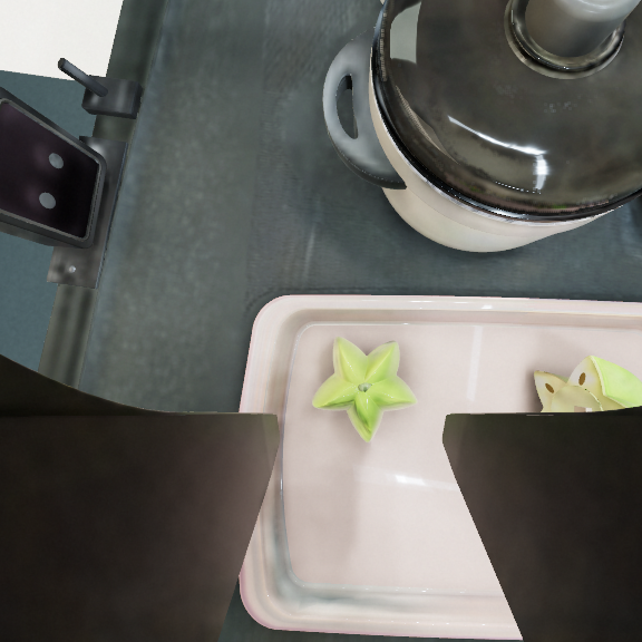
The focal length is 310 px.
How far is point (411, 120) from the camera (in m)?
0.097
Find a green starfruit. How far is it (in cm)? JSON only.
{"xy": [373, 390], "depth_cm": 12.4}
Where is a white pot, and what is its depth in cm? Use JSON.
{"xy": [480, 229], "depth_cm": 11.5}
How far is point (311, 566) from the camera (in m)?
0.146
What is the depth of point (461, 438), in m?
0.087
